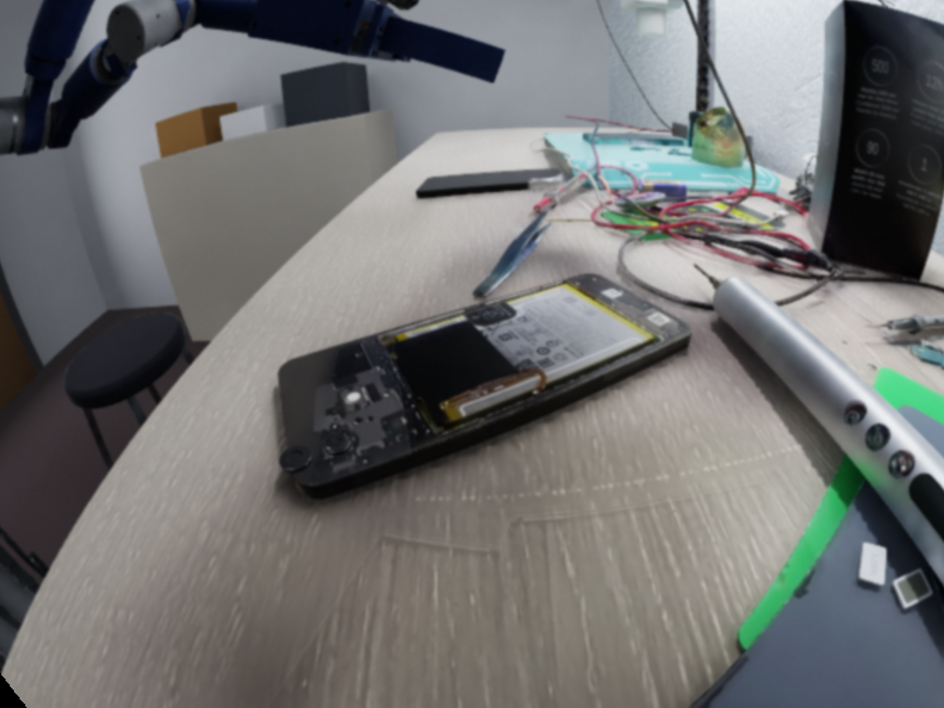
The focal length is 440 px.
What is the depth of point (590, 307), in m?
0.194
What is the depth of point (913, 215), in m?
0.207
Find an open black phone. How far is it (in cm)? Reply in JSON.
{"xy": [468, 400], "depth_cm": 14.1}
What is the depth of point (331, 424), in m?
0.131
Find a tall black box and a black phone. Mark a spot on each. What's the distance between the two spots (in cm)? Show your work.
Tall black box: at (904, 104), depth ≈ 18.2 cm
Black phone: at (447, 188), depth ≈ 41.2 cm
Difference across the image ≈ 32.2 cm
Depth difference = 41.2 − 18.2 = 23.0 cm
Total distance = √(difference across the image² + depth difference²) = √(32.2² + 23.0²) = 39.6 cm
